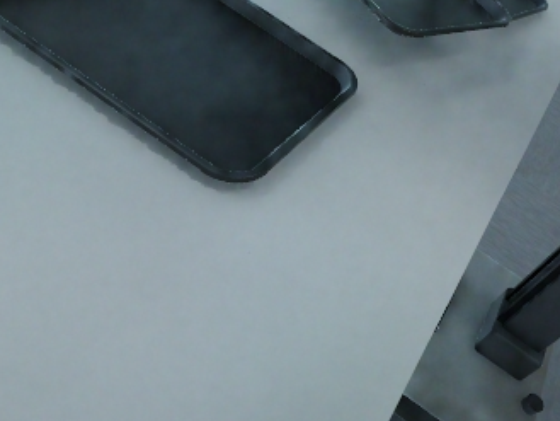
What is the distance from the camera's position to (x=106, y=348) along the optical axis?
1.500 ft

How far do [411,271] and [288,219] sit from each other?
0.482 feet

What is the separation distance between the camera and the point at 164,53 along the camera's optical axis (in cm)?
69.3

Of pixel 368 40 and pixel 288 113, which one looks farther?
pixel 368 40

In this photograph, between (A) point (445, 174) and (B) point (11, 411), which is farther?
(A) point (445, 174)

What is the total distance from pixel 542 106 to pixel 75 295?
789mm

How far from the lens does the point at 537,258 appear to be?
1.704 meters

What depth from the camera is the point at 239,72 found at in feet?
2.329

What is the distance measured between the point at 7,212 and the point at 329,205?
12.19 inches

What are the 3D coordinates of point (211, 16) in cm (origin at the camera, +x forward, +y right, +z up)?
(77.1, -9.3, 27.6)

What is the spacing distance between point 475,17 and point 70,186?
0.698 meters

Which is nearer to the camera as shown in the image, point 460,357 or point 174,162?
point 174,162

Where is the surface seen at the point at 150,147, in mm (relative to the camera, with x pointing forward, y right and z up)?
(598, -135, 68)

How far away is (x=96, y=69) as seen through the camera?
645 millimetres

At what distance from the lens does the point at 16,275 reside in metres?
0.477

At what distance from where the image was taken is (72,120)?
59.4 cm

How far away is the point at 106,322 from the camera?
470 mm
